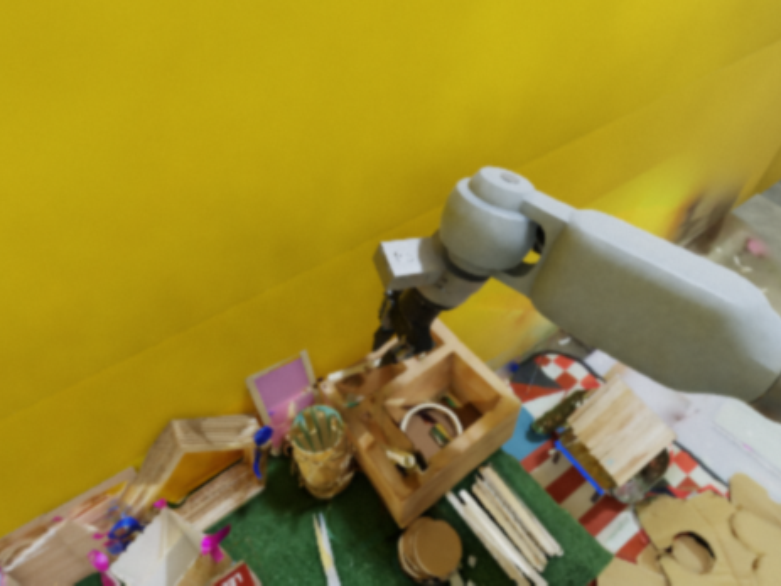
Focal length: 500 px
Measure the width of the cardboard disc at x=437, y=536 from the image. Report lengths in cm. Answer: Something like 5.7 centimeters.
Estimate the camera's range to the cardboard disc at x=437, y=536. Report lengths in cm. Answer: I'd say 62.6 centimeters.
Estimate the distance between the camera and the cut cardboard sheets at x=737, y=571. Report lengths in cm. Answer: 83.2 centimeters.
